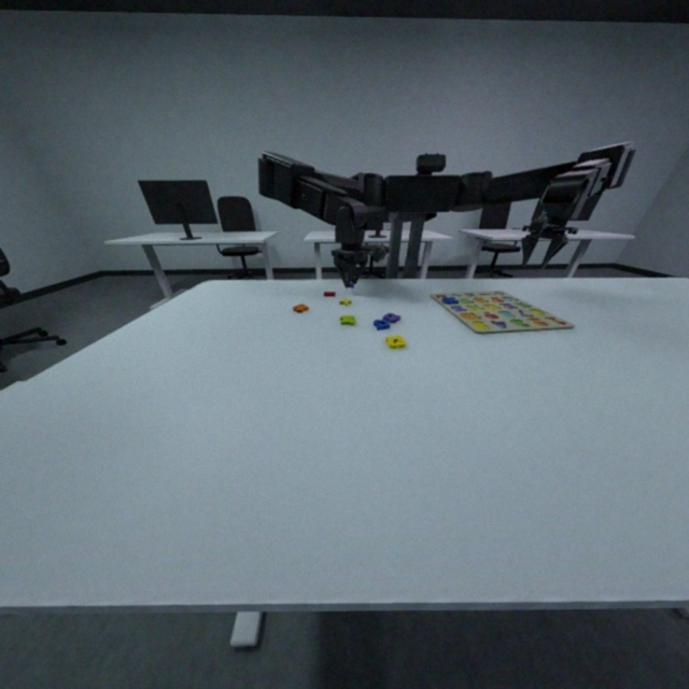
Between the spot at pixel <323, 600> and the wooden number puzzle board @ <506, 311>, the more distant from the lens is the wooden number puzzle board @ <506, 311>.
Between the spot at pixel <508, 481> and the spot at pixel <559, 211>, the more distant from the lens is the spot at pixel <559, 211>.
Between the spot at pixel <220, 374> and the spot at pixel <525, 402>, the more distant from the lens is the spot at pixel <220, 374>.
Between the spot at pixel <621, 463> and the spot at pixel <500, 679>, the more distant from the lens is the spot at pixel <500, 679>.
The real-world distance between the wooden number puzzle board @ <506, 311> and the spot at pixel <323, 600> is approximately 24.2 inches.
In the real scene, the spot at pixel <621, 463> and the spot at pixel <500, 679> are separated by 32.1 inches, point to point.
